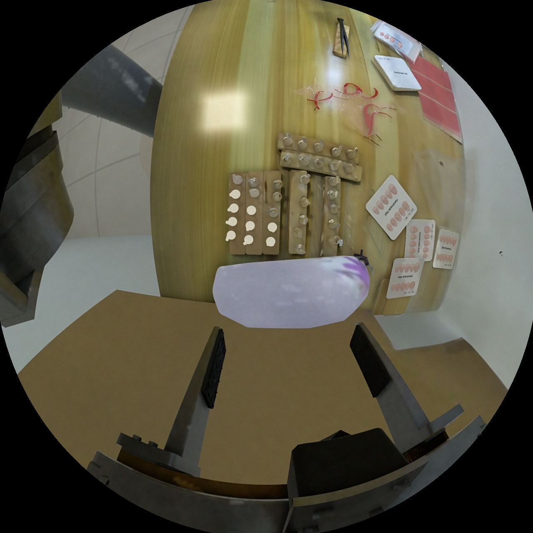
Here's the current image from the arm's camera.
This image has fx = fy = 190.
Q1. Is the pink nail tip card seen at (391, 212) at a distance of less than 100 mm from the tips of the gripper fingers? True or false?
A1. False

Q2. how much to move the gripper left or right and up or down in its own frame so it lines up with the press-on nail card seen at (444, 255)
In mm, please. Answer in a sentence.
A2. Aligning the claw with the press-on nail card seen at (444, 255) in the end effector's frame takes 322 mm to the right and 28 mm up.

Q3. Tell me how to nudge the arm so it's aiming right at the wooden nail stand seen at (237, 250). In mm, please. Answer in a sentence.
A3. Correction is 58 mm to the left and 24 mm up.

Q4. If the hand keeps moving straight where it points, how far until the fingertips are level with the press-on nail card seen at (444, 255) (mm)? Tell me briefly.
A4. Approximately 136 mm.

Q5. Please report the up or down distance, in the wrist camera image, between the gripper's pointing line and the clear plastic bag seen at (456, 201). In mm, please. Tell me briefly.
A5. Approximately 134 mm up.

